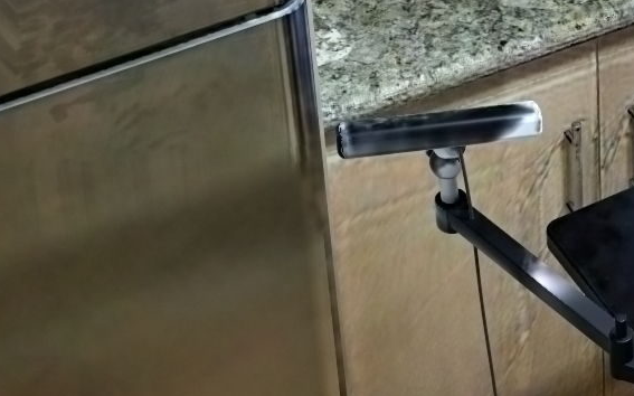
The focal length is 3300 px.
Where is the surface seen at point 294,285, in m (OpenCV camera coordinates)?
(-0.027, 0.104, 3.908)

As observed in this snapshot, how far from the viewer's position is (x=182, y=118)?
3.661 metres

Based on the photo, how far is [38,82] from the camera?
11.621 feet

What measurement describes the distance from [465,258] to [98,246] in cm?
70.6

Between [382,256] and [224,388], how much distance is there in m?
0.351

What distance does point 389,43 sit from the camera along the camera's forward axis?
4.046m

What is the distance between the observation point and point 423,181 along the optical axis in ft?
13.649

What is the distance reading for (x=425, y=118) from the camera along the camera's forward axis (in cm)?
318.0

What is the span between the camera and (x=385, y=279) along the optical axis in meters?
4.250

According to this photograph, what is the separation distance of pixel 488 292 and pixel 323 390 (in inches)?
15.23

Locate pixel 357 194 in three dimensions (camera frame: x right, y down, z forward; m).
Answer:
(0.050, -0.005, 4.126)

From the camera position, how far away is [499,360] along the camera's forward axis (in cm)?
444.9

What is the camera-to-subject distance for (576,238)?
3945 millimetres

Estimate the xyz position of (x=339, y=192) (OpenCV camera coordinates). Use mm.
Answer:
(28, -6, 4111)

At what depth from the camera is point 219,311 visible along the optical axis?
3884mm
